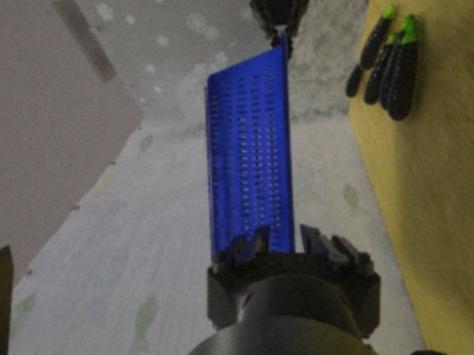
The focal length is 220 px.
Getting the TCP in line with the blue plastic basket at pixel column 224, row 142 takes 2.8 inches to the left and 3.6 inches up.
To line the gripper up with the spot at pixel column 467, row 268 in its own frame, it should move 9.5 inches to the right and 2.9 inches down.
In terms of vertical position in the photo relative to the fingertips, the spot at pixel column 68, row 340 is further down.
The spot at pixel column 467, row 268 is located 10.2 inches from the end effector's fingertips.
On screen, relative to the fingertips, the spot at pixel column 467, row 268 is lower.
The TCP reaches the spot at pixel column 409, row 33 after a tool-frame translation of 8.2 inches to the right, 10.9 inches up and 5.6 inches forward.
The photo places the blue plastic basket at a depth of 10.2 inches.
